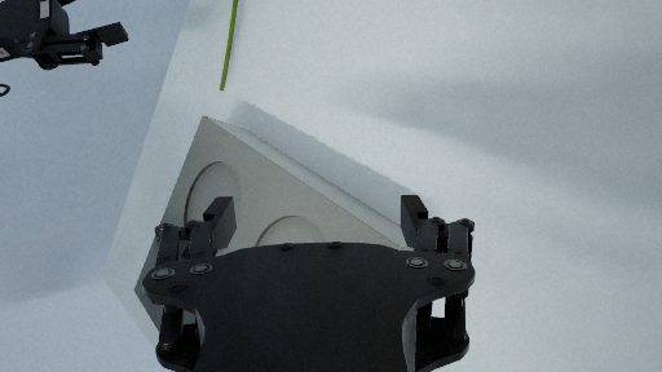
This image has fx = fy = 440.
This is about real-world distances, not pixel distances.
Measured point to point, the spot at (303,342) and the spot at (179,194) are 33.2 centimetres apart.
Measured from the camera, the spot at (179,194) is 39.7 centimetres away.
The real-world distance between the spot at (389,302) and the spot at (142,275) is approximately 36.7 centimetres.
From where the picture was taken, the spot at (142,275) is about 41.5 centimetres away.
Between the spot at (288,181) and the spot at (303,342), the one that lies farther from the camera is the spot at (288,181).
